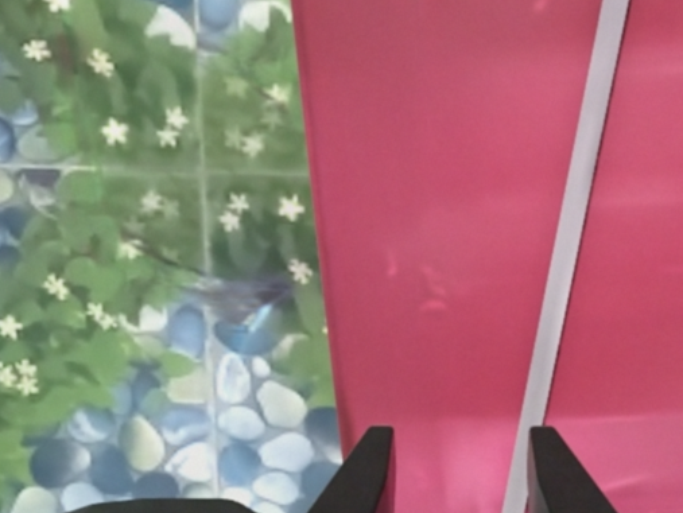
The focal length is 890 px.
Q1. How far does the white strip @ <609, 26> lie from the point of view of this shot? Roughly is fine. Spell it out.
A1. Twenty-seven centimetres.

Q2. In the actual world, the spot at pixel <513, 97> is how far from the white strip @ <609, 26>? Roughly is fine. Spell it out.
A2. Four centimetres.

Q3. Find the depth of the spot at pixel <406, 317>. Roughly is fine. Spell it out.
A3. Thirty centimetres.

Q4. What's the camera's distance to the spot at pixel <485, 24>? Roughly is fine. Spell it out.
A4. Twenty-eight centimetres.

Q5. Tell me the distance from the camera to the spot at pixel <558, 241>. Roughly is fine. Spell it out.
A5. Twenty-nine centimetres.

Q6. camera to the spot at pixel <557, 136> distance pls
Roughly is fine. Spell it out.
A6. Twenty-eight centimetres.

